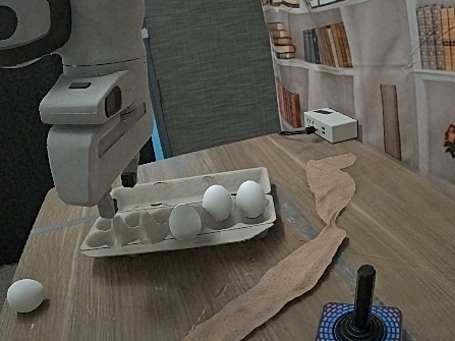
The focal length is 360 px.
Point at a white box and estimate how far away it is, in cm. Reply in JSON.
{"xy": [337, 132], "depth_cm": 79.2}
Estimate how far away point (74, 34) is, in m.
0.295
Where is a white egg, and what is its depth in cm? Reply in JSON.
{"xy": [180, 218], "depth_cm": 48.1}
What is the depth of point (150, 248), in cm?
46.5
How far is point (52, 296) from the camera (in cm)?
45.5
